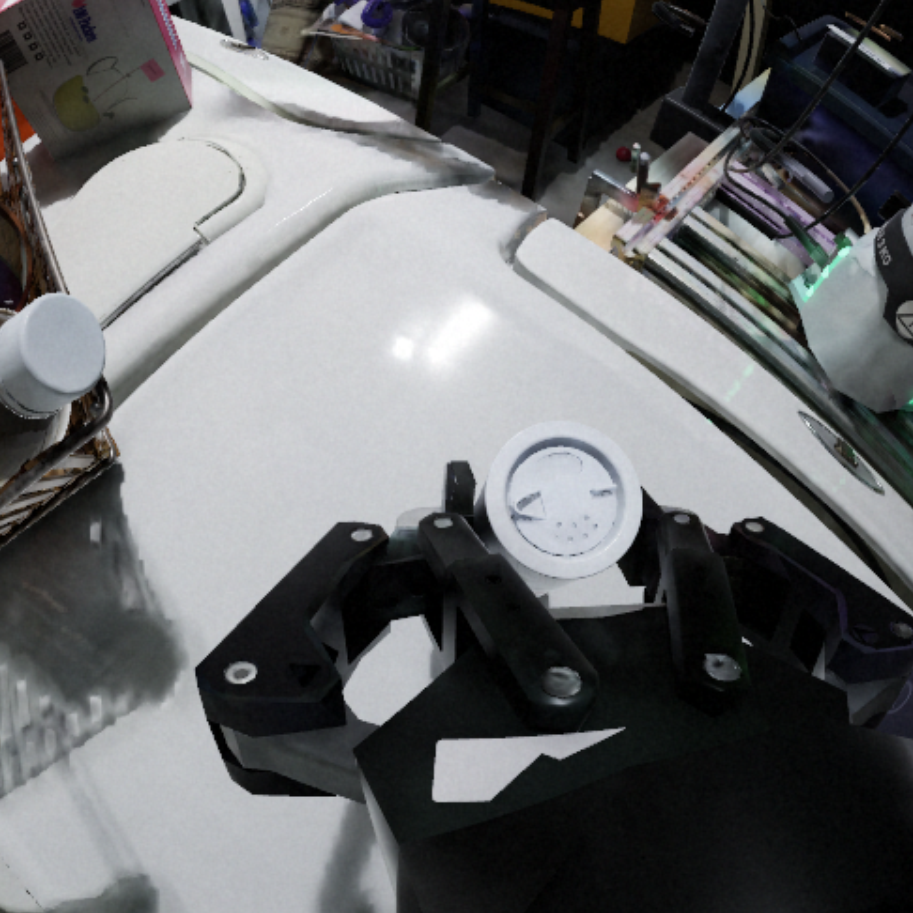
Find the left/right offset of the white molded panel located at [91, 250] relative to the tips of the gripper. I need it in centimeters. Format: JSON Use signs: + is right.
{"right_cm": -23.9}

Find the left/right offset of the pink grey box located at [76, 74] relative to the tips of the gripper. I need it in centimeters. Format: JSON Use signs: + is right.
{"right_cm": -28.2}

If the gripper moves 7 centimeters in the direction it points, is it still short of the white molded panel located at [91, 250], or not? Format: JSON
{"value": true}

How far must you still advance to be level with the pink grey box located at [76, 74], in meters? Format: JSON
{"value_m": 0.177}

